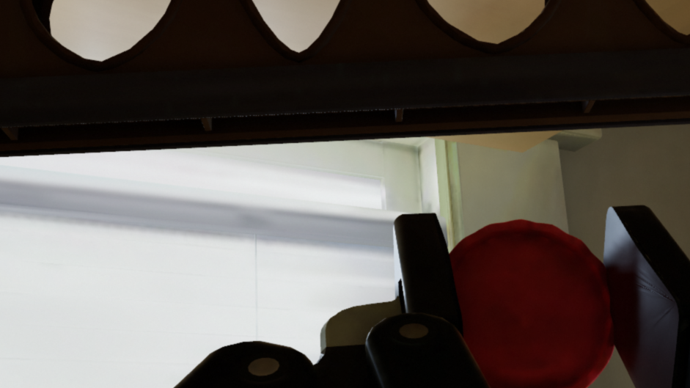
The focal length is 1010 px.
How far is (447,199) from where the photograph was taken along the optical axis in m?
0.90

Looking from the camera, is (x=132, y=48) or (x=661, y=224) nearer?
(x=661, y=224)

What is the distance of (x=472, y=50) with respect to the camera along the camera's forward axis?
18.0cm

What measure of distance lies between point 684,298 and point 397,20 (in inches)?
2.98

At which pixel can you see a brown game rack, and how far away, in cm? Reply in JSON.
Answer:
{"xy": [429, 74], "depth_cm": 17.7}

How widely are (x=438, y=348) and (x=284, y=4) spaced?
0.53 metres

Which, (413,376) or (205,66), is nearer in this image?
(413,376)

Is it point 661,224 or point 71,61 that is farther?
point 71,61

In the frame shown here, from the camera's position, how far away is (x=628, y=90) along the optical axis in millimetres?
175

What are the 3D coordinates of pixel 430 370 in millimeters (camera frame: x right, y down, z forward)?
(10, 20, 115)

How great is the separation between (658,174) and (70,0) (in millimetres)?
656

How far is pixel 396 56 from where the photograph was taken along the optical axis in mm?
180

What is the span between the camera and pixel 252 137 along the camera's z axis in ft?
0.61

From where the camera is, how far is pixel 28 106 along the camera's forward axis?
17.6cm

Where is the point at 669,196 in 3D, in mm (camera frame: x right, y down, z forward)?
(336, 3, 1036)

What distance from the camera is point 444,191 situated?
2.962 ft

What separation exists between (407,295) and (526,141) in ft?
2.46

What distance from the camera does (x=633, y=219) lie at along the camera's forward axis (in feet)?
0.52
